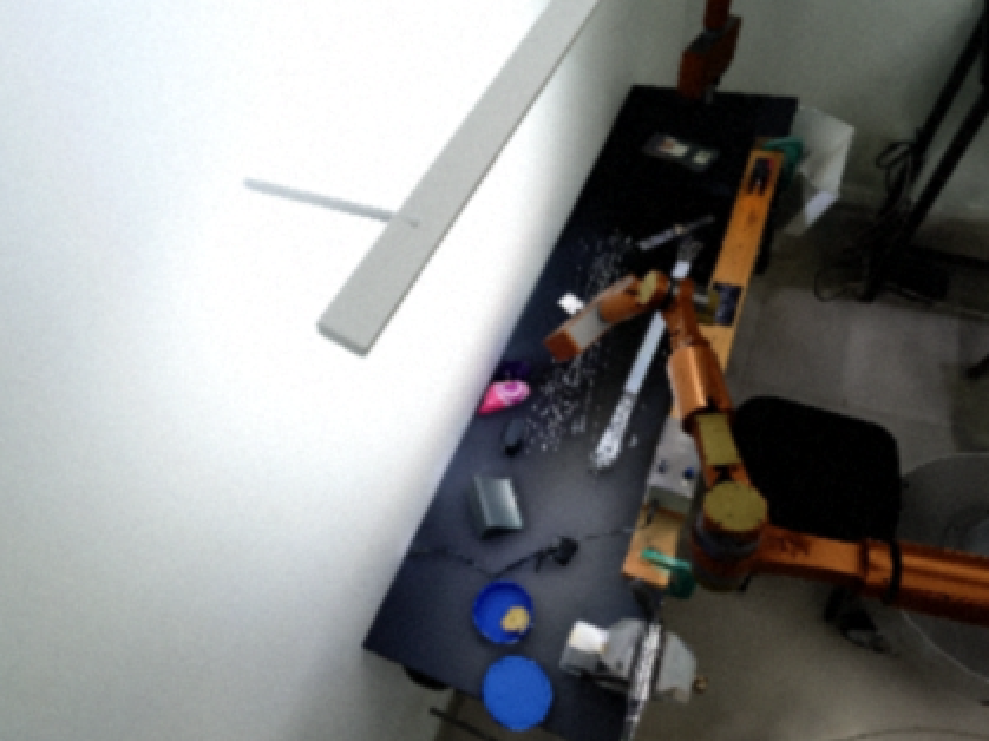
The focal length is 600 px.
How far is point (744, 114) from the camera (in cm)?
143.5
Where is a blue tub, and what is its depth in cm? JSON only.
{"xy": [499, 605], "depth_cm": 92.0}
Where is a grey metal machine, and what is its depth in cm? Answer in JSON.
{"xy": [638, 654], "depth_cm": 78.5}
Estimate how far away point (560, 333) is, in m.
0.913
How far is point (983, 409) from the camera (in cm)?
181.2
